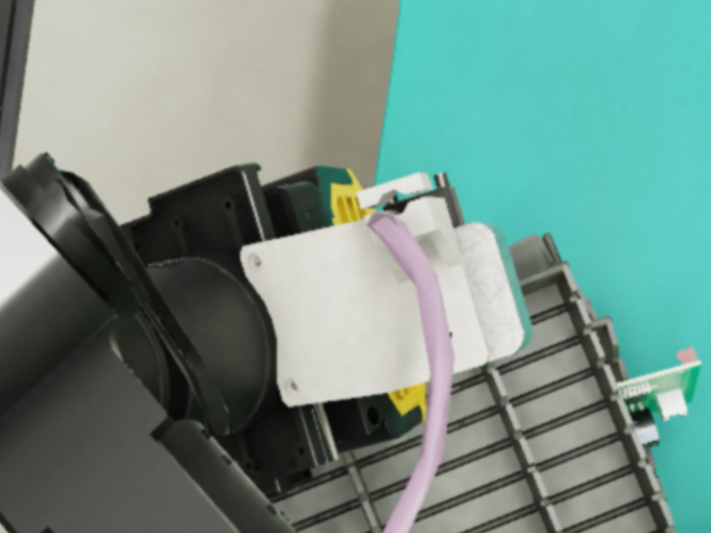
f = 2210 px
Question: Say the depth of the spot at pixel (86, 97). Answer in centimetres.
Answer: 164.7 cm.

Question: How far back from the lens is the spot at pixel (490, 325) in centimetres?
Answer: 66.7 cm.

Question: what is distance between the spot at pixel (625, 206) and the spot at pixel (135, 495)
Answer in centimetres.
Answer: 38.7 cm.

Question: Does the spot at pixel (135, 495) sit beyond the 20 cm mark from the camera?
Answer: Yes.

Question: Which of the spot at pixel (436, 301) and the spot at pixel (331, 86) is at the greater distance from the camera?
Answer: The spot at pixel (331, 86).

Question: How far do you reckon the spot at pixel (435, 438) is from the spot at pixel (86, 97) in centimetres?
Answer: 110.9 cm.

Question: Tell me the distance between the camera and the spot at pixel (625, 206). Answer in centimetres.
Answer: 92.0 cm.

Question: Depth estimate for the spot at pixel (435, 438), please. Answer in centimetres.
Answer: 57.3 cm.

